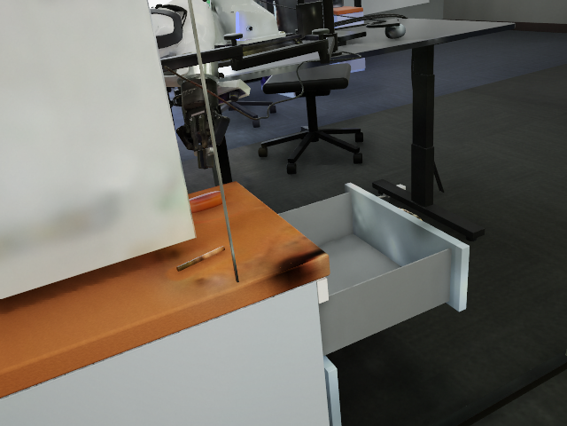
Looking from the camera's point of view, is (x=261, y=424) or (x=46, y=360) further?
(x=261, y=424)

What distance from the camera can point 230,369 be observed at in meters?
0.771

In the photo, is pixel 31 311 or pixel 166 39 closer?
pixel 31 311

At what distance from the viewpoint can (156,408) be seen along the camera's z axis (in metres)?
0.735

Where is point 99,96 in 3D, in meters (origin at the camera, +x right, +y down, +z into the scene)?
(-0.232, -0.147, 0.646)

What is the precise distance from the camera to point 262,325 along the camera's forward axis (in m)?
0.769

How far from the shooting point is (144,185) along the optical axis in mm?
713

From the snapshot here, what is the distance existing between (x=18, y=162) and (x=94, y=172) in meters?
0.090

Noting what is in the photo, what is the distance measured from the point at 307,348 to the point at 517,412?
636mm

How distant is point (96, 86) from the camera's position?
64.1cm

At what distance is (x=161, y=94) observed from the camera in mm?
681

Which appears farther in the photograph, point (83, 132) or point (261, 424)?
point (261, 424)

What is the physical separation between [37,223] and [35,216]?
1.0 centimetres

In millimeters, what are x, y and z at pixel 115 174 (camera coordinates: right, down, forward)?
(-226, -52, 689)

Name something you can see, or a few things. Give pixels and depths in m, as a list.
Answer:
- thin stick (190, 262): 0.789 m

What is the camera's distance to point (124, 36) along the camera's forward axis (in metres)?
0.636

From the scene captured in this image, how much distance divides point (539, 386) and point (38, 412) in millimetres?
1094

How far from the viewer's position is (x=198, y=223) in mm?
928
